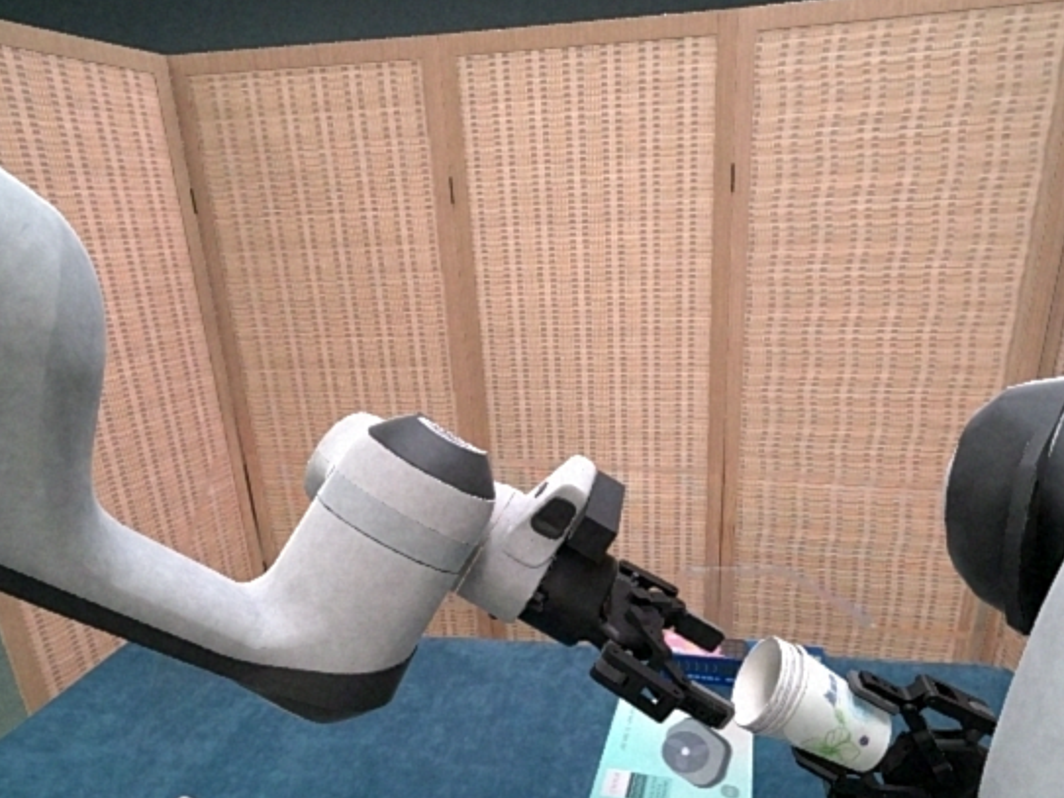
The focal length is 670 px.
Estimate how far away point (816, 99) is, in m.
1.07
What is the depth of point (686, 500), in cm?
134.3
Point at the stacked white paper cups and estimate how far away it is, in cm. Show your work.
Pixel: (851, 728)
Edges: (819, 756), (845, 682)
Size in the image = sqrt((845 - 819)^2 + (756 - 682)^2) = 78 px
Physical size: about 5.7 cm
Distance from the camera = focal length * physical size / size in the image = 670 * 5.7 / 78 = 49.0 cm
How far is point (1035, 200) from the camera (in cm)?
103.8
